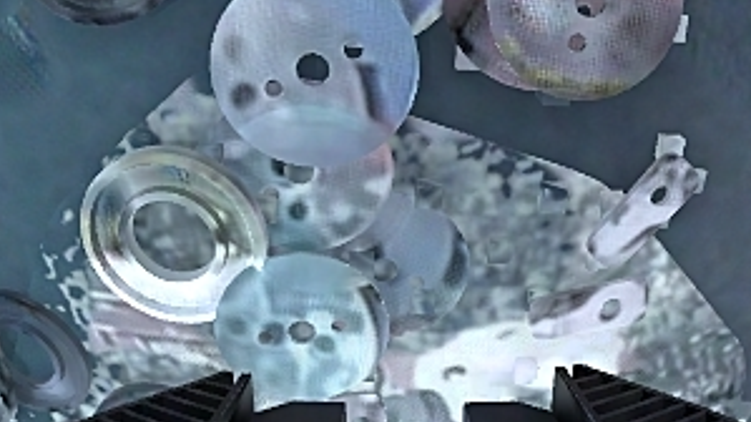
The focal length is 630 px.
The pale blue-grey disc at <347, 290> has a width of 44mm.
